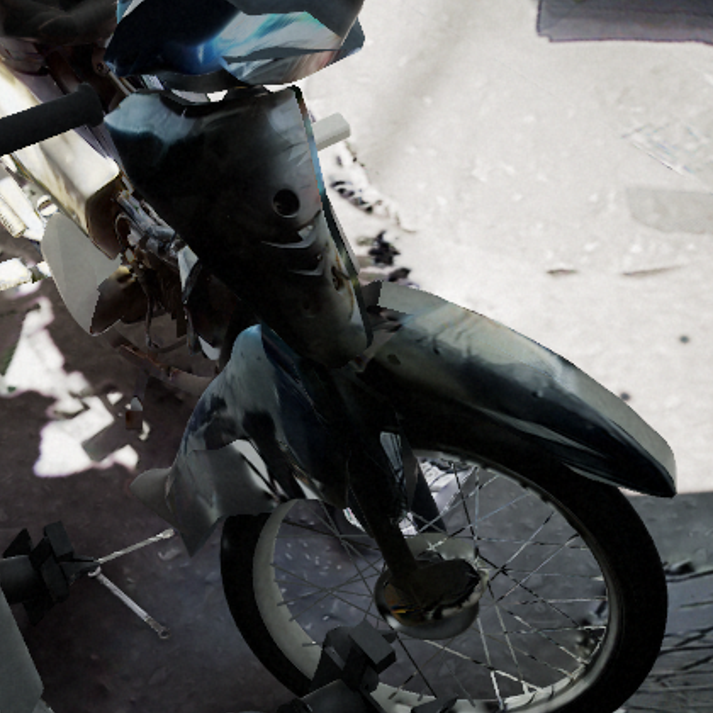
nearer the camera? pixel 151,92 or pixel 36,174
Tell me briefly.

Pixel 151,92, I think.

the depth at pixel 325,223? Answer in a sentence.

It's 6.1 ft away.

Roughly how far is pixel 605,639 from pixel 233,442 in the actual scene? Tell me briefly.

Straight line: 1.6 ft.

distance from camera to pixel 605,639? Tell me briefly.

About 7.2 ft from the camera.

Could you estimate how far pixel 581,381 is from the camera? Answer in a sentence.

Its depth is about 6.6 ft.

